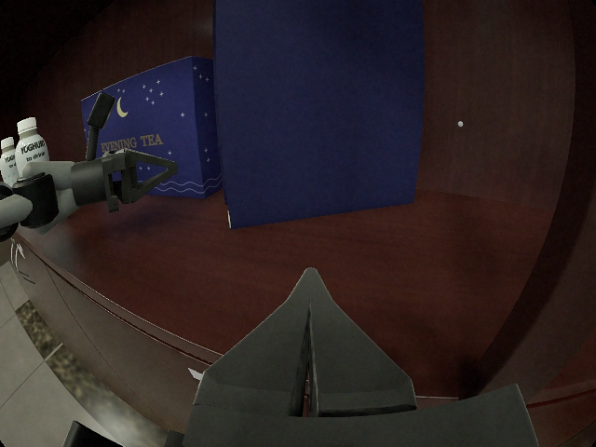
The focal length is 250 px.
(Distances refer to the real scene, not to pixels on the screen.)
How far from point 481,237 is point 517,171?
0.228 meters

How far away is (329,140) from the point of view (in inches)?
11.20

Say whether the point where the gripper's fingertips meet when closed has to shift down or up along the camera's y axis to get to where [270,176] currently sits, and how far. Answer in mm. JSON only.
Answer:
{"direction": "up", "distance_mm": 79}

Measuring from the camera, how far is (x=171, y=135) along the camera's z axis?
14.10 inches

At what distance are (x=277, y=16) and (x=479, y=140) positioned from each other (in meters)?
0.378

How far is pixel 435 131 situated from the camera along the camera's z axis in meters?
0.376

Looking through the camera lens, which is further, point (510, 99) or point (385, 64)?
point (510, 99)

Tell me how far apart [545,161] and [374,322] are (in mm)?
485

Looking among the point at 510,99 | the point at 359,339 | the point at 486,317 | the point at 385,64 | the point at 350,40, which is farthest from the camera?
the point at 510,99

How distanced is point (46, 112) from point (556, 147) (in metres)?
1.778

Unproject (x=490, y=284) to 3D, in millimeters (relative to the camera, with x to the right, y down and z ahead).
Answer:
(179, 57, 185)

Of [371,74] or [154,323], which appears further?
[371,74]

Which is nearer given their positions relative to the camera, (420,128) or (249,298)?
(249,298)

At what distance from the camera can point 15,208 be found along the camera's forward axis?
14.3cm

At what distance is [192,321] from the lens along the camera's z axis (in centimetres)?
16.5

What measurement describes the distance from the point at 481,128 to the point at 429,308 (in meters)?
0.364

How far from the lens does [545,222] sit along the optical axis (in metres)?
0.295

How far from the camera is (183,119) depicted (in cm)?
34.0

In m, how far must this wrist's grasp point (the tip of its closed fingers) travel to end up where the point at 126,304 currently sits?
0.167

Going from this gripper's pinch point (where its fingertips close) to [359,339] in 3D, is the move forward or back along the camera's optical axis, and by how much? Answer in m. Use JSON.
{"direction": "back", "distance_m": 0.060}

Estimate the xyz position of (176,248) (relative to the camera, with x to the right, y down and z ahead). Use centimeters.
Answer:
(-13.4, 2.7, 25.8)

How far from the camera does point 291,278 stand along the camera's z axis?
8.35 inches

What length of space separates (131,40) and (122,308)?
2.269ft

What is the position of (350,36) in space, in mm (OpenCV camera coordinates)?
(61, -217, 235)

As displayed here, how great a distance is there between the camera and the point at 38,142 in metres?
0.255

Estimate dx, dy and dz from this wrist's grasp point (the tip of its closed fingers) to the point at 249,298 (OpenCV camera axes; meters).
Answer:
(-0.044, 0.033, 0.074)

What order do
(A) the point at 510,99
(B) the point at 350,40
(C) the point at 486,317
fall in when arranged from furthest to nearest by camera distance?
(A) the point at 510,99
(B) the point at 350,40
(C) the point at 486,317
